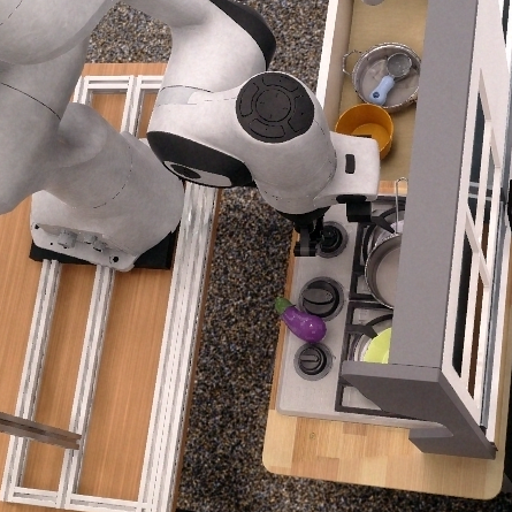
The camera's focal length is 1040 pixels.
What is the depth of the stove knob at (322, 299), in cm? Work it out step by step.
True size ≈ 4.7 cm
Edge pixels: (301, 299), (339, 299)
Apparent size = 339 − 301 = 38 px
Depth = focal length × true size / apparent size = 1040 × 4.7 / 38 = 128.6 cm
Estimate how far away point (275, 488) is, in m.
1.81
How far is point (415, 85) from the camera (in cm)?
146.7
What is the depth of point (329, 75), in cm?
142.5
